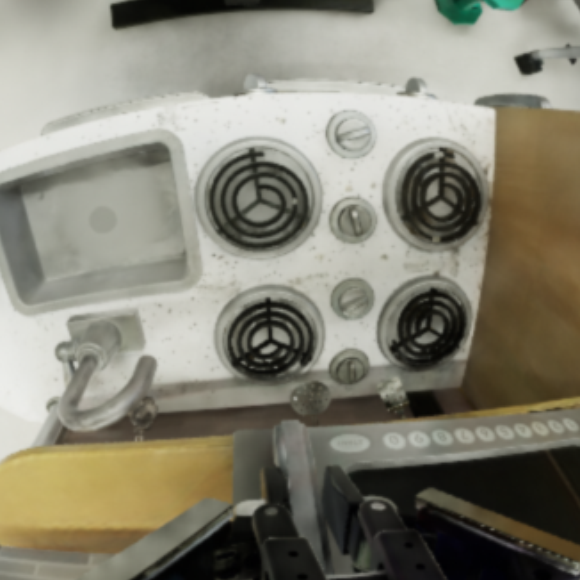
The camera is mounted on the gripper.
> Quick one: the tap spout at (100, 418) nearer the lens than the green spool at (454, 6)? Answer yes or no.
yes
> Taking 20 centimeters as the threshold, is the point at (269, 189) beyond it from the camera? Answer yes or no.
yes
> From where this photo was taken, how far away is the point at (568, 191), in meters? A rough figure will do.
0.31 meters
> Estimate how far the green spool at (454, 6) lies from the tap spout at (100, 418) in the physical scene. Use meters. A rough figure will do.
1.16 meters
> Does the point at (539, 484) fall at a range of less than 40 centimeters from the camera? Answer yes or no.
yes
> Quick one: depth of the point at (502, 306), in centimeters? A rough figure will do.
44 centimeters
